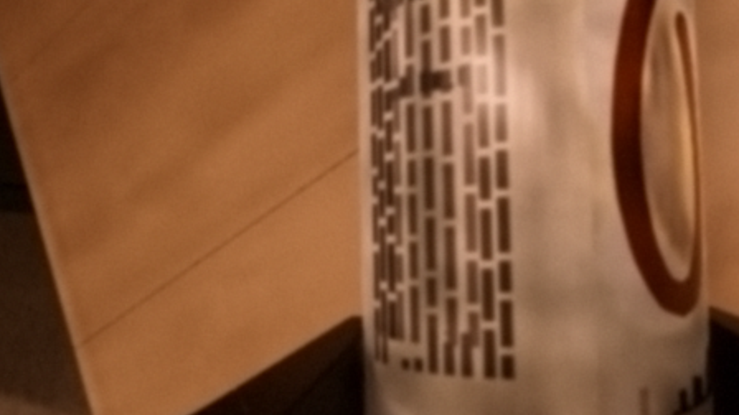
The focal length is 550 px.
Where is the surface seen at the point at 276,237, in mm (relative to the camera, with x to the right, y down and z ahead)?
(-35, 12, 227)

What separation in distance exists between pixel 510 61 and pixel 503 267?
29mm

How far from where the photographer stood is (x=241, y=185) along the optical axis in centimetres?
23.9

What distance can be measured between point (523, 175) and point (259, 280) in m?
0.172

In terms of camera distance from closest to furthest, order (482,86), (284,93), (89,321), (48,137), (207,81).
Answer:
(482,86), (284,93), (207,81), (89,321), (48,137)

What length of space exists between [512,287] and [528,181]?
1.5 centimetres

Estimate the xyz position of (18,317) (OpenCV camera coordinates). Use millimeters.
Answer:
(-633, 205, 1154)

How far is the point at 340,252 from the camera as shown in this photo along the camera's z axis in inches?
8.26

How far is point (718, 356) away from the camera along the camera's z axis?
0.279 ft

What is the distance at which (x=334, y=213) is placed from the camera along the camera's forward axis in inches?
8.38

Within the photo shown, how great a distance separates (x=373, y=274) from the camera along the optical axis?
9.3 centimetres

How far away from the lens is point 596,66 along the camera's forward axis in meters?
0.074

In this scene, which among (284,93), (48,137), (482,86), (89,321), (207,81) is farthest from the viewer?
(48,137)

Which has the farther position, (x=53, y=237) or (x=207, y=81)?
(x=53, y=237)

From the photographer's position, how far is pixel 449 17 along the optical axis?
0.080 meters

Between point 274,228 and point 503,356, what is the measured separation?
6.46 inches

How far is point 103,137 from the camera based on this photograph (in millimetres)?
290

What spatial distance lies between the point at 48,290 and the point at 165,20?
0.992 meters

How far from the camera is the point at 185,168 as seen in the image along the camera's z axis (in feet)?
0.847

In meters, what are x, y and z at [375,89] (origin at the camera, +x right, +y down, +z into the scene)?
(0.002, -0.020, 0.093)

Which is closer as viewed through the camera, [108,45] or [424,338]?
[424,338]

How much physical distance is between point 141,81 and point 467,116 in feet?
0.774

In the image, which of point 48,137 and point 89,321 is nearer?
point 89,321
